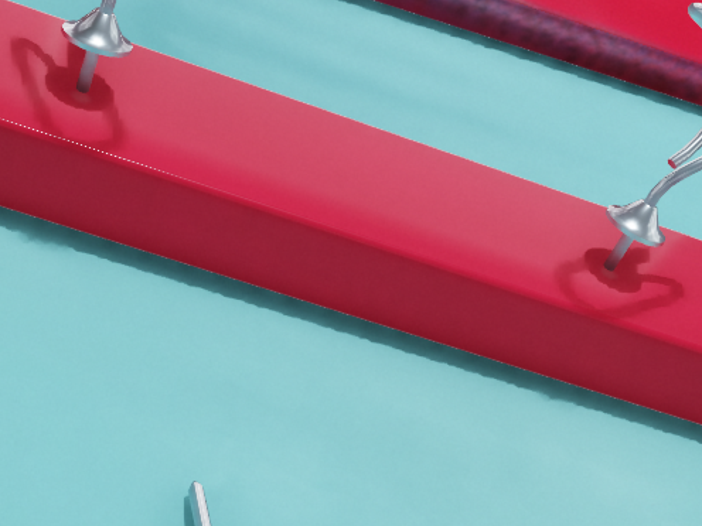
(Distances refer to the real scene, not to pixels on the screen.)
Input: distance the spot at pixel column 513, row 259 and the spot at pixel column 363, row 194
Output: 31 millimetres.
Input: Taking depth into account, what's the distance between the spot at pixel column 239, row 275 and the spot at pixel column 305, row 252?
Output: 13 millimetres.
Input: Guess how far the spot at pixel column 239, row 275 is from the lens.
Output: 275 millimetres.
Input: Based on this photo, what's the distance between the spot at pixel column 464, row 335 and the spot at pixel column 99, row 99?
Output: 80 millimetres.
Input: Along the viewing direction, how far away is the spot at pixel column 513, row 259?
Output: 285 millimetres.
